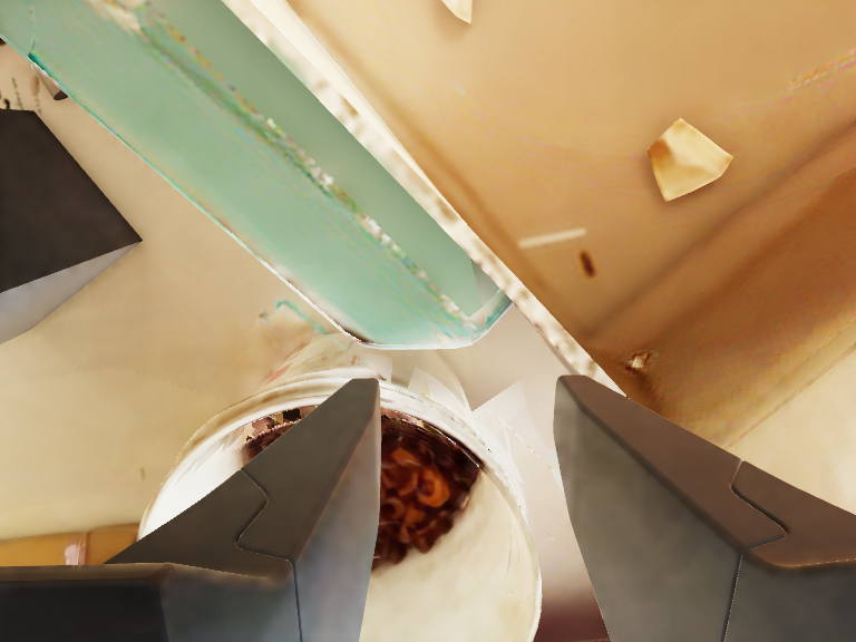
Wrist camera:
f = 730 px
Q1. For the fingers to point straight at the tan offcut @ <677, 172>, how much horizontal and vertical travel is needed?
A1. right 62 millimetres, up 17 millimetres

Q2. Is the arm lined up on the spot at pixel <265, 119>, give or take 30 millimetres? Reply YES or NO.
A2. NO

Q3. What is the projected distance from the fingertips to the tan offcut @ <677, 172> along the approach direction?
A3. 92 millimetres

Q4. Is the target, the spot at pixel <693, 281>, left or right of where the fingers are?
A4. right

Q5. From the wrist camera, does the spot at pixel <399, 197> show up left or right of the gripper?
A5. left

Q6. In the direction the gripper is pointing, how far off is the spot at pixel <693, 281>?
A6. 78 millimetres

Q7. Along the tool's up/down axis, how far is the spot at pixel <399, 197> from the gripper's pointing line?
A7. up 9 millimetres

